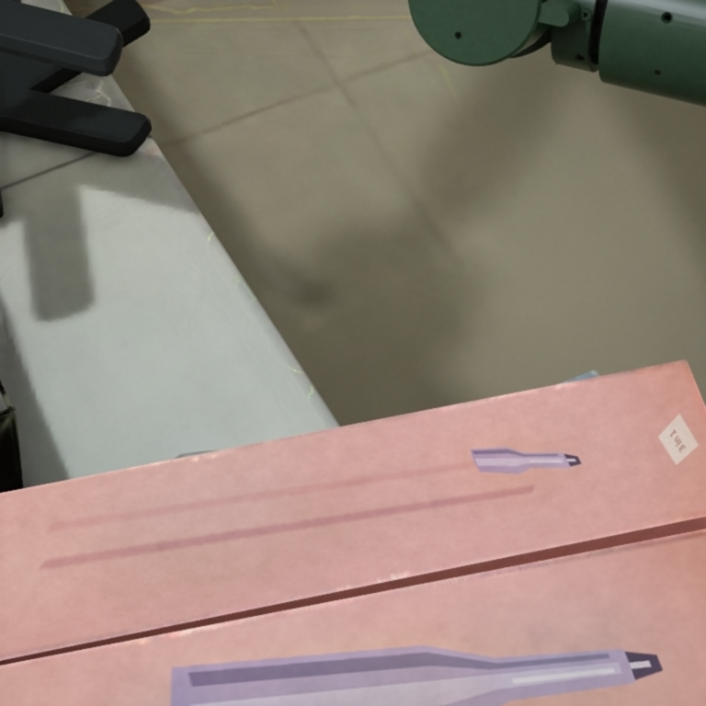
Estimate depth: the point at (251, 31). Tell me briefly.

I'd say 296.5 centimeters.

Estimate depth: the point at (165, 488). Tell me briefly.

I'd say 114.4 centimeters.

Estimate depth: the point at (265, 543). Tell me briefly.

I'd say 112.5 centimeters.

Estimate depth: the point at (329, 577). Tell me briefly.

I'd say 111.3 centimeters.

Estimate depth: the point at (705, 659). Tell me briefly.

I'd say 108.3 centimeters.

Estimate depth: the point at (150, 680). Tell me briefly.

I'd say 108.3 centimeters.

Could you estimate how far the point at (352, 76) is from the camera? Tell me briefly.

The depth is 291.5 centimeters.

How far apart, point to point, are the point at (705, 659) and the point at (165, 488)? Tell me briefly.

About 23.2 centimeters apart.

